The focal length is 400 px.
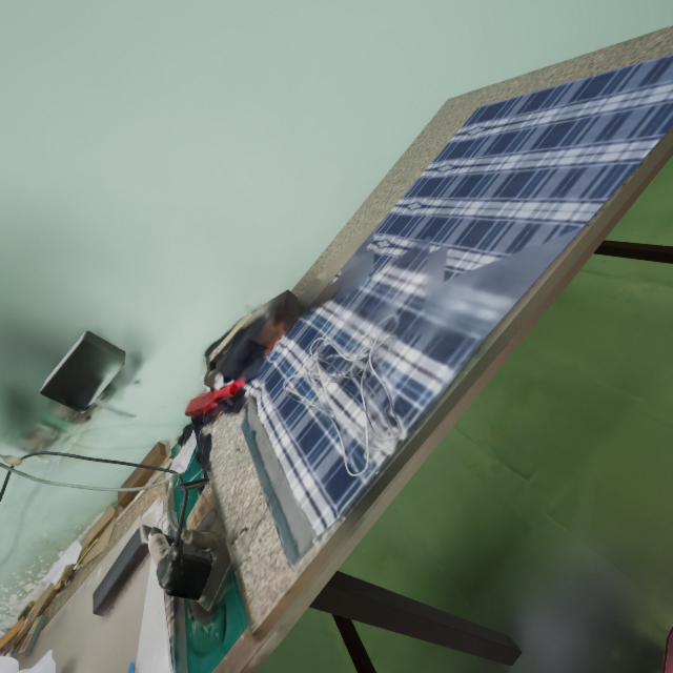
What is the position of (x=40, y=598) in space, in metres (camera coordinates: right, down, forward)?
(-0.923, 0.818, 1.233)

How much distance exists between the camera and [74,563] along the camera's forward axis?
1204 mm

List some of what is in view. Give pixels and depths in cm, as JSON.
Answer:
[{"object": "steam iron", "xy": [202, 561], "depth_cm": 73.2}, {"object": "blue checked cloth", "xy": [506, 233], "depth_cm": 73.4}, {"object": "green sheet", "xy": [207, 647], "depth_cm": 69.5}, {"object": "dark grey block", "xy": [110, 585], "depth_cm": 93.4}]

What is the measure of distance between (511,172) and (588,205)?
23.8 cm

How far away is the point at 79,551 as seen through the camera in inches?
48.19

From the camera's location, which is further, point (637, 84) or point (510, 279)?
point (637, 84)

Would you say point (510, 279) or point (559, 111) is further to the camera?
point (559, 111)

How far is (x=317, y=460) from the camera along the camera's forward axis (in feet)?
2.406

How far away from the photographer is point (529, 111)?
92.2 centimetres

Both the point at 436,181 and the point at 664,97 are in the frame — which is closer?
the point at 664,97

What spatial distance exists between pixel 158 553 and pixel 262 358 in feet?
1.794

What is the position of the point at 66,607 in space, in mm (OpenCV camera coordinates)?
(-749, 752, 1099)

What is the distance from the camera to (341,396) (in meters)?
0.792

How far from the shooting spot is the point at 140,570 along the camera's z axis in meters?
0.944

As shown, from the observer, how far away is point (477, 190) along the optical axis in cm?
88.0

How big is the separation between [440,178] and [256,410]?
0.767 meters

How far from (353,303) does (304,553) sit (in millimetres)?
553

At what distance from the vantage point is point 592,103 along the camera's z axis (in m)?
0.780
